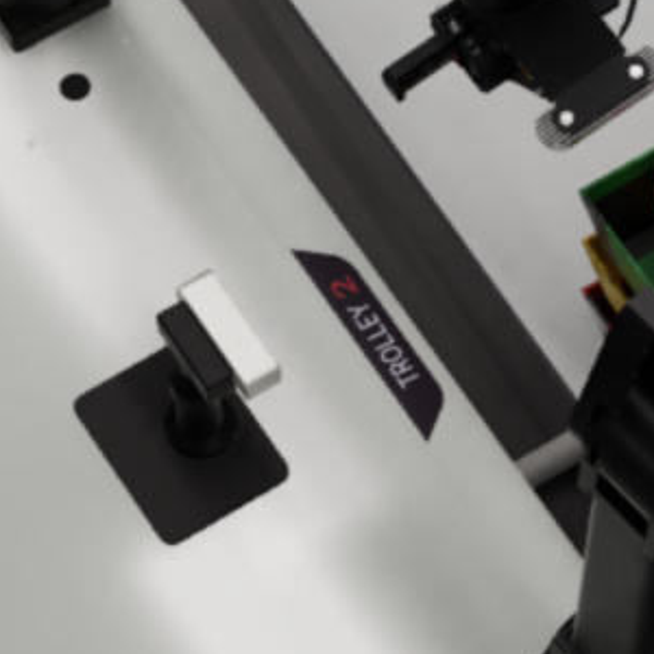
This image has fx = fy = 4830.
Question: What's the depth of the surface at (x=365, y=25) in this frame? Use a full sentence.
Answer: From the lens, the surface at (x=365, y=25) is about 9.8 feet away.

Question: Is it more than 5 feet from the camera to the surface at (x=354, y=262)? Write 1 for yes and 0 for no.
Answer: 1

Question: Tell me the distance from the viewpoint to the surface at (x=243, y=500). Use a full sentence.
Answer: Measured from the camera, the surface at (x=243, y=500) is 9.0 feet away.

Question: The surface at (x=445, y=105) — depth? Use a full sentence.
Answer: The distance from the camera to the surface at (x=445, y=105) is 9.8 feet.

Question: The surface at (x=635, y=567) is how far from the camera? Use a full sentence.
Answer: The surface at (x=635, y=567) appears at a camera distance of 7.9 feet.

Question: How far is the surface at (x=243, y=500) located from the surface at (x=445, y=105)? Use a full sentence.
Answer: A string stretched from the surface at (x=243, y=500) to the surface at (x=445, y=105) would measure 1.1 feet.

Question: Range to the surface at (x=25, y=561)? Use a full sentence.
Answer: The distance from the camera to the surface at (x=25, y=561) is 9.0 feet.

